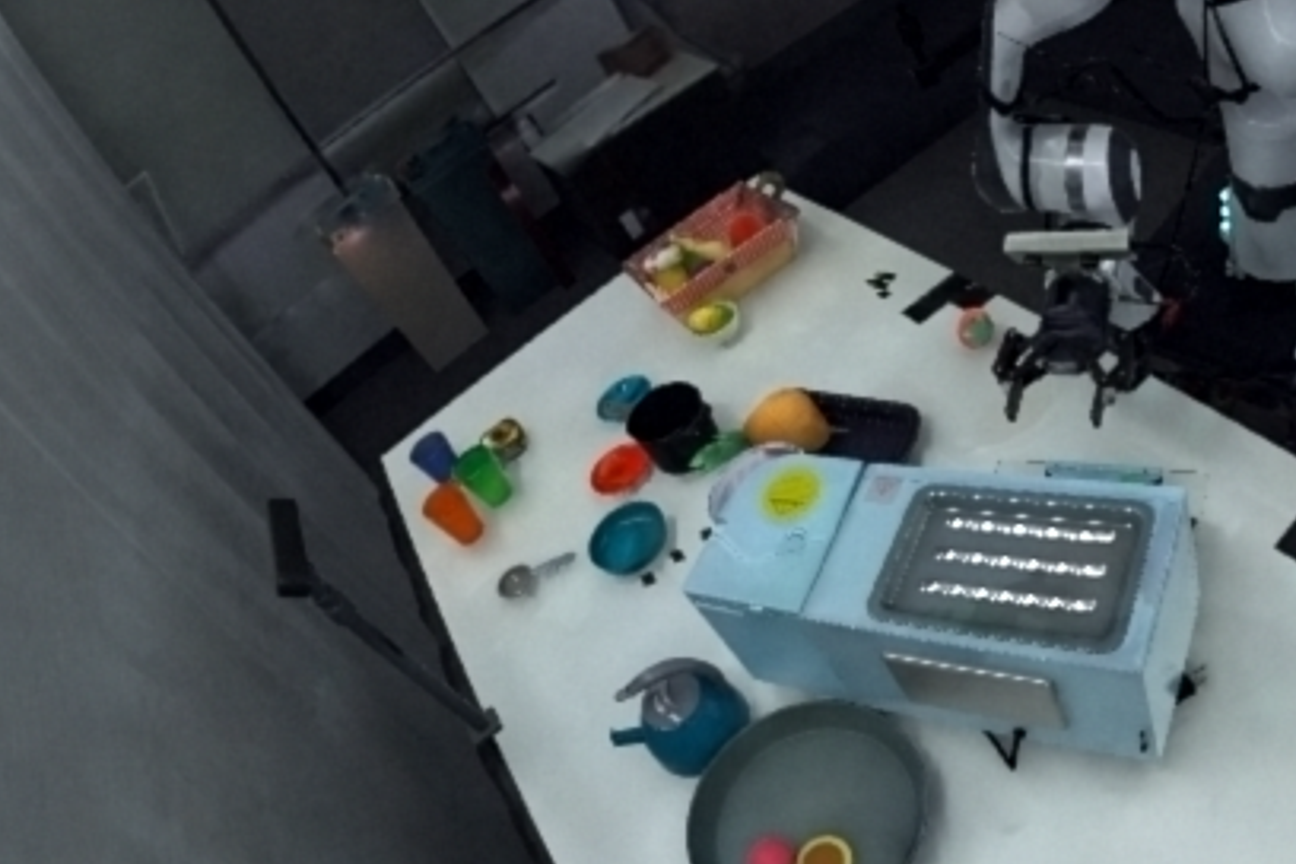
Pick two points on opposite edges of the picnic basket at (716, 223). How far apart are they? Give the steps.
Real size: about 28.3 cm
Edge pixels: (654, 299), (793, 203)
Size in pixels = sqrt((793 - 654)^2 + (299 - 203)^2) = 169 px
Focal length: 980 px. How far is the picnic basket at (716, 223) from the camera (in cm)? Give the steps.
Distance = focal length * real size / size in pixels = 980 * 28.3 / 169 = 164.1 cm
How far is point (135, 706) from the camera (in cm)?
92.9
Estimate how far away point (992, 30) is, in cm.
93.1
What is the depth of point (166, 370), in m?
1.790
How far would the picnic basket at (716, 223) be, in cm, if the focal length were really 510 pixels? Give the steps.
Distance = focal length * real size / size in pixels = 510 * 28.3 / 169 = 85.4 cm
